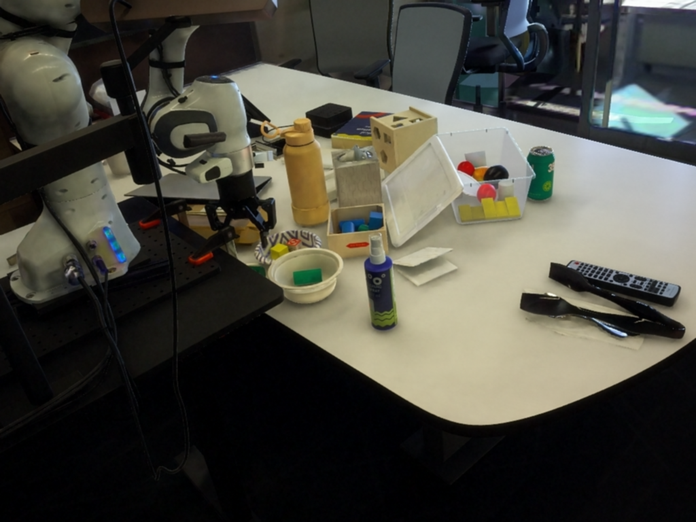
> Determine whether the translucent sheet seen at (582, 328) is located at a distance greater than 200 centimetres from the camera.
No
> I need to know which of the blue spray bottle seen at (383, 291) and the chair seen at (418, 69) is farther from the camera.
Looks like the chair.
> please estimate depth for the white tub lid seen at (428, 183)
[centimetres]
I'd say 148 centimetres.
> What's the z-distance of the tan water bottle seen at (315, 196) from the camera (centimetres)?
It's about 151 centimetres away.
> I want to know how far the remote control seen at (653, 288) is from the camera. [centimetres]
The depth is 114 centimetres.
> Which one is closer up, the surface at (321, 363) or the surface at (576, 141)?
Closer: the surface at (576, 141)
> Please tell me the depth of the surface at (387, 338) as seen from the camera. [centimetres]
I'd say 114 centimetres.
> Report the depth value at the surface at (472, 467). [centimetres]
Maybe 179 centimetres.
